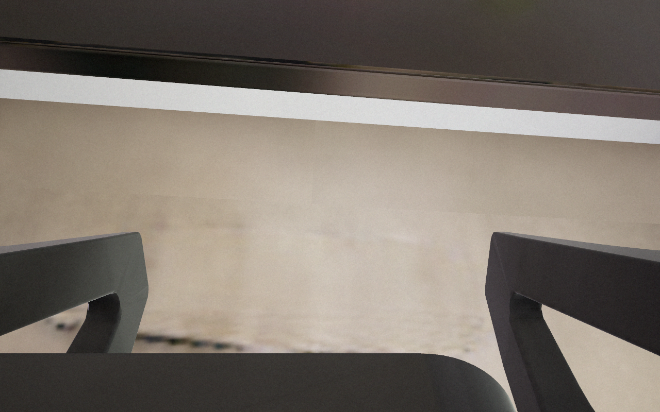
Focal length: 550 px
### What's the distance from the claw tips to the spot at pixel (484, 67)?
268 mm

### In 3D, how far are the fingertips from the spot at pixel (640, 68)?
328 mm

### In the wrist camera image, what side-to-side and up-down translation aligns the tool tip with the spot at pixel (656, 63)?
right: 213 mm; up: 4 mm

